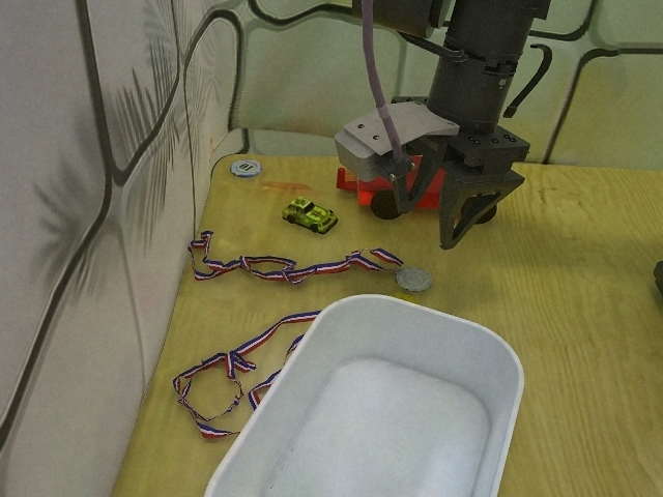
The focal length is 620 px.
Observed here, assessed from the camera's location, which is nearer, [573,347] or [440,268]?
[573,347]

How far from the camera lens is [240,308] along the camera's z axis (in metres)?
0.59

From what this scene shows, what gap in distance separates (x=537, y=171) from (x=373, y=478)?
49.3 centimetres

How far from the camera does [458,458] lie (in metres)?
0.47

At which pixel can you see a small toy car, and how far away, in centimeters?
(294, 212), 68.6 centimeters

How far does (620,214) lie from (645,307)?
6.20 inches

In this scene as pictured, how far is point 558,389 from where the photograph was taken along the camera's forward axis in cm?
52.0

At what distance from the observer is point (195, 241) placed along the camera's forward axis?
2.116ft

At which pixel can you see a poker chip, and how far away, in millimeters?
(246, 167), 776 millimeters

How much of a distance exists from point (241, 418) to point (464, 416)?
17.6 centimetres

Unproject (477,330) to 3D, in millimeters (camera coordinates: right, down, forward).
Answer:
(113, 64, 484)

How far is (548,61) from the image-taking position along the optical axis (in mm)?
473

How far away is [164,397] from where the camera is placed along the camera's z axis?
504mm

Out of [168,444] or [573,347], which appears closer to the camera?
[168,444]

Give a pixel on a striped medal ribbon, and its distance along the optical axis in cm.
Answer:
[306,316], 57.4 cm

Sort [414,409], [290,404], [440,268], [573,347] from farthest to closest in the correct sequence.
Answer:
1. [440,268]
2. [573,347]
3. [414,409]
4. [290,404]

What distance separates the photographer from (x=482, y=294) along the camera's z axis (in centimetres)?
61.0

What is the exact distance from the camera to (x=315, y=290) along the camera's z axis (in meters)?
0.61

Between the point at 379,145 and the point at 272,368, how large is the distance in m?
0.21

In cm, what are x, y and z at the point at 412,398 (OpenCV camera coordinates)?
(6.6, 12.2, 50.7)
